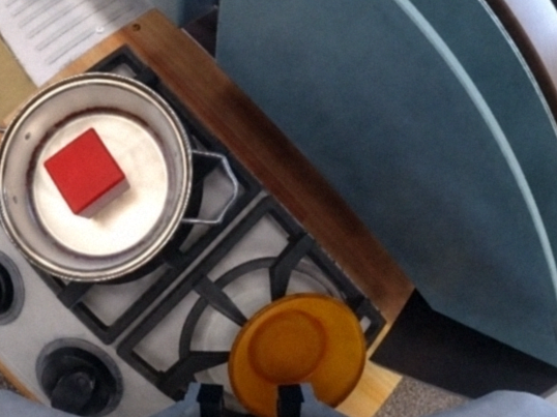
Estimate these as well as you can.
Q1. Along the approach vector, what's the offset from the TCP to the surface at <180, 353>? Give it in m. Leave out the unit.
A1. 0.035

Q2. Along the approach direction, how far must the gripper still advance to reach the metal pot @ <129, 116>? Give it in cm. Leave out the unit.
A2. 3.4

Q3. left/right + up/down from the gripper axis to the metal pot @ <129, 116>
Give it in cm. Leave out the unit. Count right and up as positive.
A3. (-6.8, 13.6)

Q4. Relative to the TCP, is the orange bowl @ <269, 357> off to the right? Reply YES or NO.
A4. YES

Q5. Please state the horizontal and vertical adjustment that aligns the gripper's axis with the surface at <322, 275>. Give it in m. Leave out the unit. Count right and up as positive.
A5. (0.046, 0.042)

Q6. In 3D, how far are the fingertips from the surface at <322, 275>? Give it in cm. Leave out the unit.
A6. 9.1

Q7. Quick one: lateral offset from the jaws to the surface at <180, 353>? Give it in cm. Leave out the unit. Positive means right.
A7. -4.0

